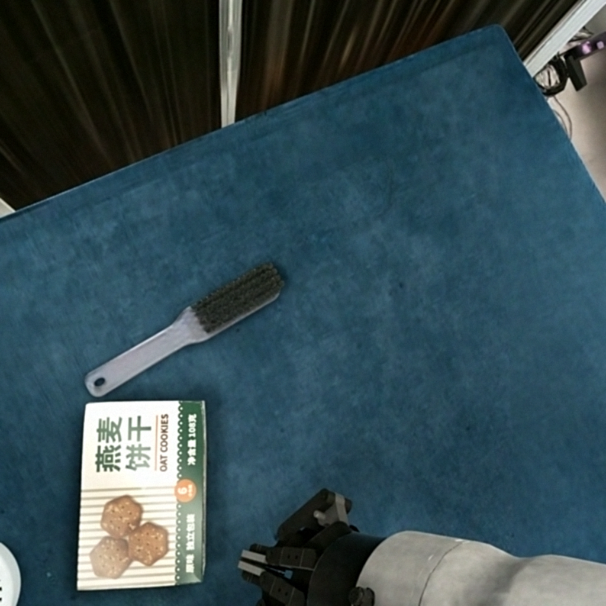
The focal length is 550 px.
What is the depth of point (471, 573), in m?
0.260
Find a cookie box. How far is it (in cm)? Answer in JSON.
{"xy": [134, 451], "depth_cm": 46.6}
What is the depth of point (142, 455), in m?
0.466
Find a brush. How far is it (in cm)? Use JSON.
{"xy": [261, 291], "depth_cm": 52.5}
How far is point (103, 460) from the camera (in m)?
0.461
